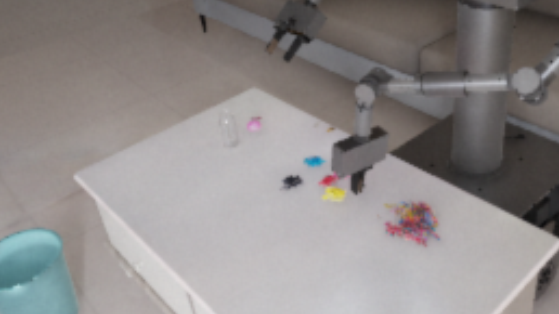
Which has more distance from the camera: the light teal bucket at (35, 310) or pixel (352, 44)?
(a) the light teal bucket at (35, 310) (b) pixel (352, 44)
(b) pixel (352, 44)
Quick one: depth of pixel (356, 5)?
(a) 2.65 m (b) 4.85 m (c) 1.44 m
(a) 2.65 m
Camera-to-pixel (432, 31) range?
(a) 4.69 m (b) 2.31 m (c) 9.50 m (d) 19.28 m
(b) 2.31 m
